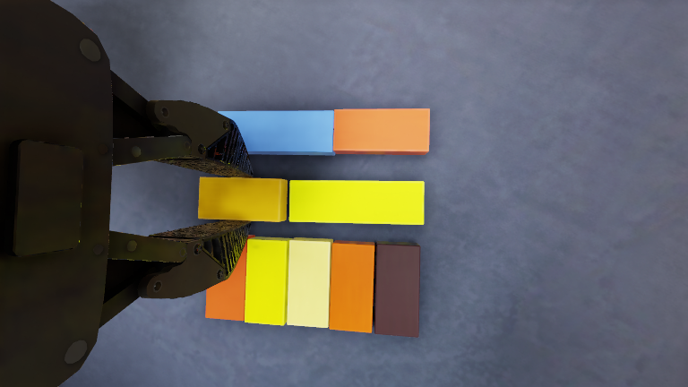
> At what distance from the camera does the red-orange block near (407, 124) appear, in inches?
It's roughly 7.2 inches from the lens.
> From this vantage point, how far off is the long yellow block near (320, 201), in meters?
The depth is 0.187 meters.
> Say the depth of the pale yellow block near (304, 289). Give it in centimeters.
It's 18.7 centimeters away.
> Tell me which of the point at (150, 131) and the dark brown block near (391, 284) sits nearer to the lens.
I'd say the point at (150, 131).
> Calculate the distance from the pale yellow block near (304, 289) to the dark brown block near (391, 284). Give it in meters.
About 0.058 meters.
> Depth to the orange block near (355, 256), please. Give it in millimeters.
Maybe 183 millimeters.
